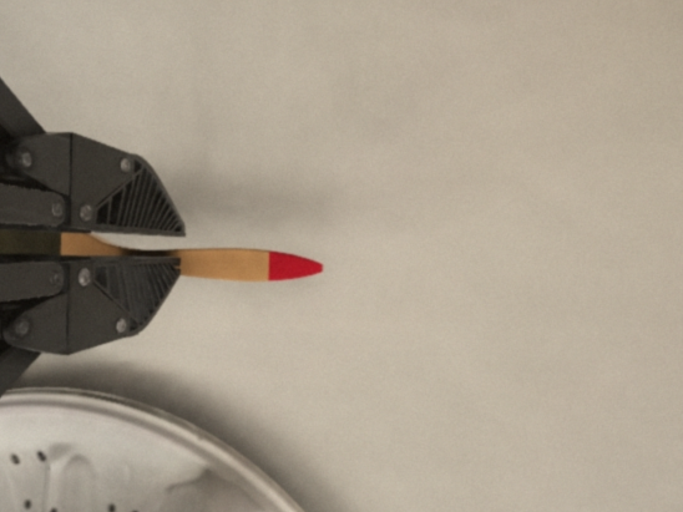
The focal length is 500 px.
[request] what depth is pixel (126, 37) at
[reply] 23.1 centimeters
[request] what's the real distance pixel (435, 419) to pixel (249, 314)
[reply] 9.5 centimeters
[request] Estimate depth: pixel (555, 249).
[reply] 21.2 centimeters
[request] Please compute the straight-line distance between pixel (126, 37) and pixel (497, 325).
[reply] 21.3 centimeters
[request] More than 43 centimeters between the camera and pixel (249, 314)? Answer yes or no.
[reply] no
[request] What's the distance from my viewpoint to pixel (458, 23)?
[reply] 21.6 centimeters
